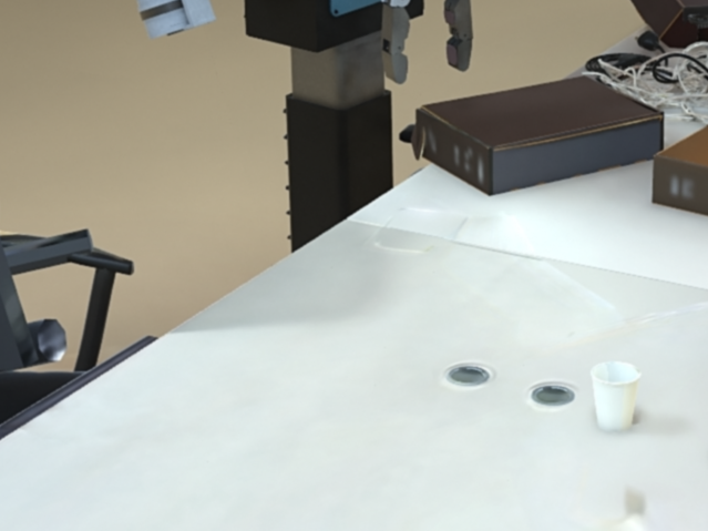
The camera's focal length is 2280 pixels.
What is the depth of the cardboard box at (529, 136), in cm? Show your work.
Physical span ≈ 41.7 cm
Opposite edges: (415, 158), (663, 112)
Span in pixels = sqrt((663 - 415)^2 + (158 - 112)^2) = 252 px
Distance = focal length * physical span / span in pixels = 2280 * 41.7 / 252 = 377.3 cm
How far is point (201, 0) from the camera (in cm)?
357.9
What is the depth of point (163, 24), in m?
3.590
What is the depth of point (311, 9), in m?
3.811
